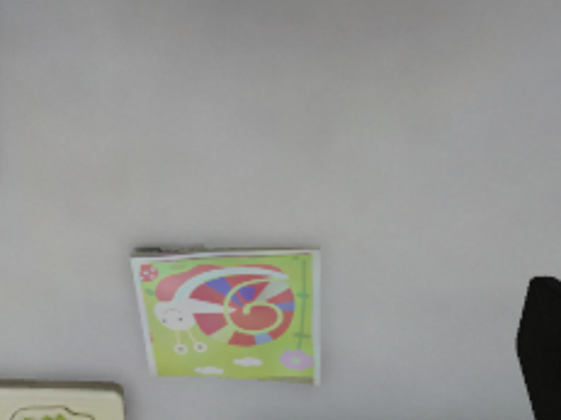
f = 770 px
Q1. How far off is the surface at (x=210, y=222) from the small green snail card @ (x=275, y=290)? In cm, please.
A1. 3.9 cm

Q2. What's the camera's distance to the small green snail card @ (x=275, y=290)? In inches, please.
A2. 11.5 in

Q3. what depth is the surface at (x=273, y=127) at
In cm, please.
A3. 25.4 cm

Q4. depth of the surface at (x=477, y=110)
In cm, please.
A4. 25.4 cm

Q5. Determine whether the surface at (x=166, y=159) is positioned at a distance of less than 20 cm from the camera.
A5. no

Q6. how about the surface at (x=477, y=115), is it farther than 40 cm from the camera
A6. no

